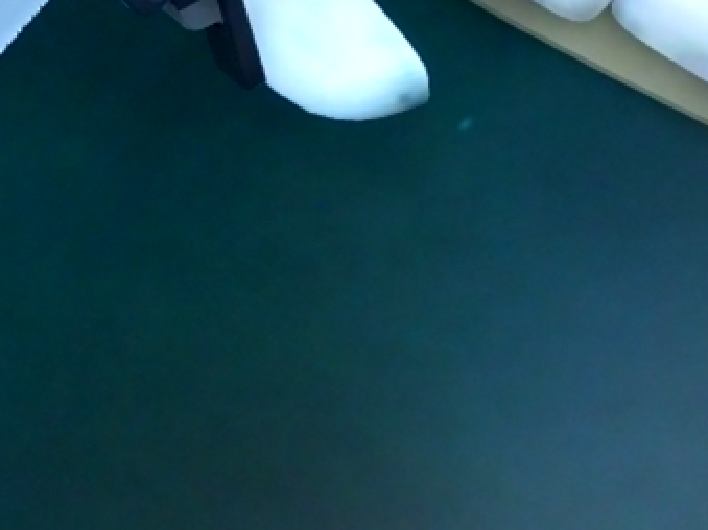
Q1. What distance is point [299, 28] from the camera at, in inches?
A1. About 26.5 inches

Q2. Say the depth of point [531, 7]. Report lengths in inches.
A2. About 30.1 inches

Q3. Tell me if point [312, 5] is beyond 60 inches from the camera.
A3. No

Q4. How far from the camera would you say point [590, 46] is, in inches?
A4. About 29.8 inches

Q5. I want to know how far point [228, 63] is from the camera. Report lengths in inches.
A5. About 26.9 inches

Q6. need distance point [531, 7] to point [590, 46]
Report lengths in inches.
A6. About 1.0 inches

